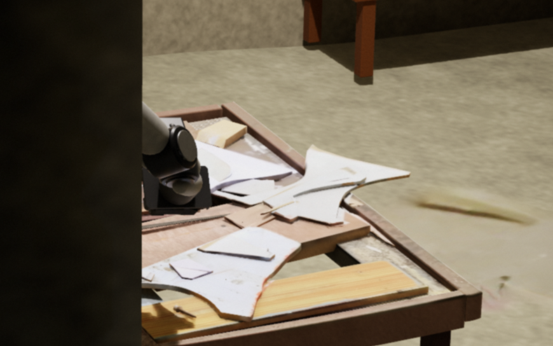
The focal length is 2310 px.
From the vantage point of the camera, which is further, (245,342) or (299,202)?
(299,202)

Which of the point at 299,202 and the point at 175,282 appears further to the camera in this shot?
the point at 299,202

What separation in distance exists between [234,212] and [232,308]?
387mm

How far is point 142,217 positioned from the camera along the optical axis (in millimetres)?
3846

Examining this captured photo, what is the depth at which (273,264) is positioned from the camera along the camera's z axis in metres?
3.616

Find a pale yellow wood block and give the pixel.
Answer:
(220, 129)

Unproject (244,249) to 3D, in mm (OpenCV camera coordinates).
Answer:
(-51, 121, 3654)

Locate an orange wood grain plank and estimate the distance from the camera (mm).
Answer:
[270,305], 3490 mm

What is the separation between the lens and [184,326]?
341.7 cm

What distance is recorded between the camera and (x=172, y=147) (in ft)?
10.582

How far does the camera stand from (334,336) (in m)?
3.455

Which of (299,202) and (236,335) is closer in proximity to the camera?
(236,335)

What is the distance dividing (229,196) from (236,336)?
52.8cm

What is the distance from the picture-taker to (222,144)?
4.136 m

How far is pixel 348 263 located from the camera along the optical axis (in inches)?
146.50

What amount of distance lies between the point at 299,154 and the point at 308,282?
54.8cm

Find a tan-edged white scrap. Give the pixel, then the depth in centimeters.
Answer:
[328,180], 392.6 centimeters

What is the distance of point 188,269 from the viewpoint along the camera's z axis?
11.759 ft

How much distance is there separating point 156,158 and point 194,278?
1.221 feet

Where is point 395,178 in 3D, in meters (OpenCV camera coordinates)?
(0.203, 0.009, 3.968)
